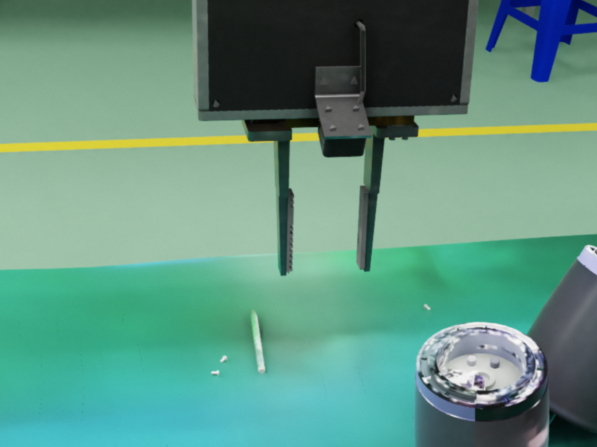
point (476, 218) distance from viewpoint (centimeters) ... 241.1
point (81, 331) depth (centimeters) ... 66.9
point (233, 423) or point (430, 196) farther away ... point (430, 196)
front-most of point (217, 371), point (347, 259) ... point (217, 371)
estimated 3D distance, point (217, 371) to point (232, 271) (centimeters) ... 12.5
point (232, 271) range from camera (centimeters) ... 74.5
